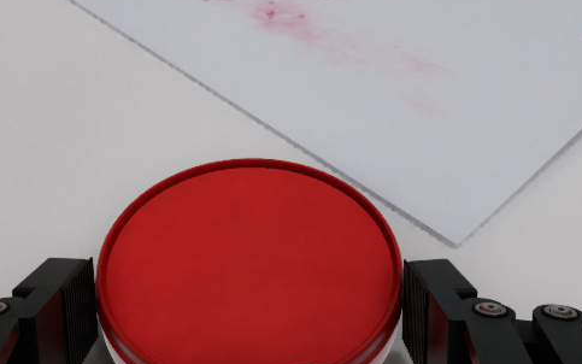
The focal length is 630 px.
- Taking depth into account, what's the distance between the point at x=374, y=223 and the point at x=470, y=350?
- Approx. 2.1 in
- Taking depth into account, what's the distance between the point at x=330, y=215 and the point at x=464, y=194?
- Approx. 2.2 in
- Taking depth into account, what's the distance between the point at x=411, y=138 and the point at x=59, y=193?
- Approx. 4.2 in
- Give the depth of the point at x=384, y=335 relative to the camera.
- Approx. 4.8 in
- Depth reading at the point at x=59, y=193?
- Approx. 7.1 in
